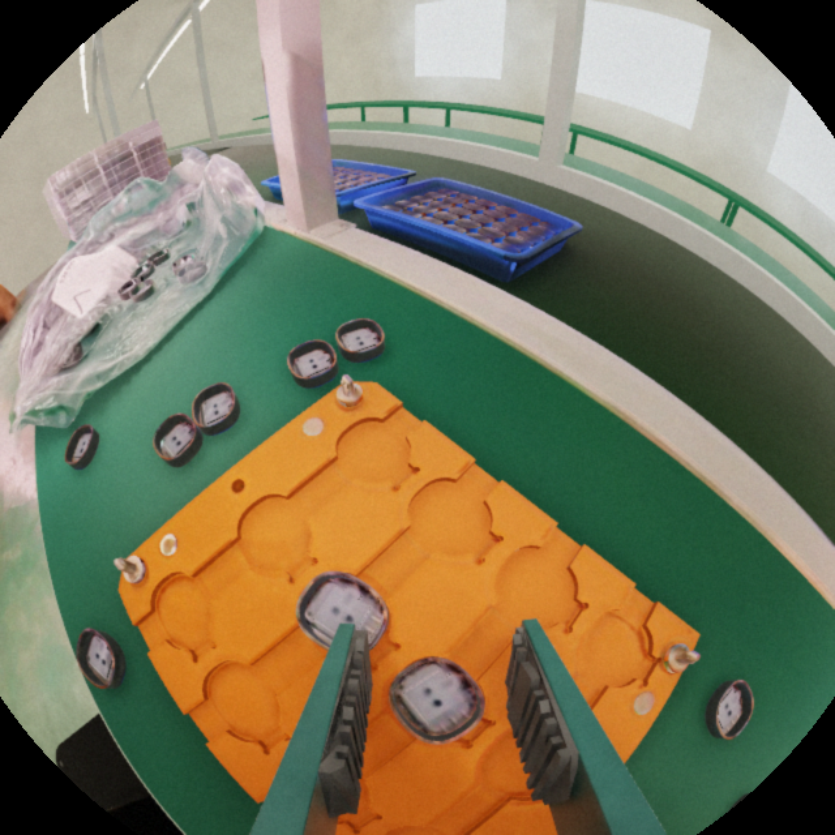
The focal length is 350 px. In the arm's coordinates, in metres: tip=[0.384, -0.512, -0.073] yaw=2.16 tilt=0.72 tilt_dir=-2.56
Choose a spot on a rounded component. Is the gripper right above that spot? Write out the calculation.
Rounded component: pixel (360, 334)
Where the gripper would land: (435, 656)
Error right in the image ≈ -0.038 m
Error up in the image ≈ 0.159 m
Image right, in the arm's axes = (cos(yaw), sin(yaw)) = (cos(2.16), sin(2.16)) = (-0.556, 0.831)
Image up, in the arm's axes = (-sin(yaw), cos(yaw)) = (-0.831, -0.556)
Move = error right × image right + error up × image up = -0.038 × (-0.556, 0.831) + 0.159 × (-0.831, -0.556) = (-0.111, -0.120) m
New position = tip + move = (0.384, -0.512) + (-0.111, -0.120) = (0.273, -0.632) m
Distance to move = √((-0.111)² + (-0.120)²) = 0.163 m
Lined up (within 0.02 m)? 0.163 ≥ 0.02, so no
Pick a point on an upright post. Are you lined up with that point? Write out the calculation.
Upright post: pixel (305, 206)
Where the gripper would land: (435, 656)
Error right in the image ≈ -0.104 m
Error up in the image ≈ 0.305 m
Image right, in the arm's axes = (cos(yaw), sin(yaw)) = (cos(2.16), sin(2.16)) = (-0.556, 0.831)
Image up, in the arm's axes = (-sin(yaw), cos(yaw)) = (-0.831, -0.556)
Move = error right × image right + error up × image up = -0.104 × (-0.556, 0.831) + 0.305 × (-0.831, -0.556) = (-0.196, -0.256) m
New position = tip + move = (0.384, -0.512) + (-0.196, -0.256) = (0.188, -0.768) m
Distance to move = √((-0.196)² + (-0.256)²) = 0.322 m
Lined up (within 0.02 m)? 0.322 ≥ 0.02, so no
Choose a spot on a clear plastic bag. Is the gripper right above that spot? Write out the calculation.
Clear plastic bag: pixel (223, 215)
Where the gripper would land: (435, 656)
Error right in the image ≈ -0.165 m
Error up in the image ≈ 0.268 m
Image right, in the arm's axes = (cos(yaw), sin(yaw)) = (cos(2.16), sin(2.16)) = (-0.556, 0.831)
Image up, in the arm's axes = (-sin(yaw), cos(yaw)) = (-0.831, -0.556)
Move = error right × image right + error up × image up = -0.165 × (-0.556, 0.831) + 0.268 × (-0.831, -0.556) = (-0.131, -0.286) m
New position = tip + move = (0.384, -0.512) + (-0.131, -0.286) = (0.253, -0.798) m
Distance to move = √((-0.131)² + (-0.286)²) = 0.315 m
Lined up (within 0.02 m)? 0.315 ≥ 0.02, so no
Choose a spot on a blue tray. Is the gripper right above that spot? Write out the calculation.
Blue tray: pixel (517, 265)
Where the gripper would land: (435, 656)
Error right in the image ≈ 0.083 m
Error up in the image ≈ 0.285 m
Image right, in the arm's axes = (cos(yaw), sin(yaw)) = (cos(2.16), sin(2.16)) = (-0.556, 0.831)
Image up, in the arm's axes = (-sin(yaw), cos(yaw)) = (-0.831, -0.556)
Move = error right × image right + error up × image up = 0.083 × (-0.556, 0.831) + 0.285 × (-0.831, -0.556) = (-0.283, -0.089) m
New position = tip + move = (0.384, -0.512) + (-0.283, -0.089) = (0.101, -0.601) m
Distance to move = √((-0.283)² + (-0.089)²) = 0.297 m
Lined up (within 0.02 m)? 0.297 ≥ 0.02, so no
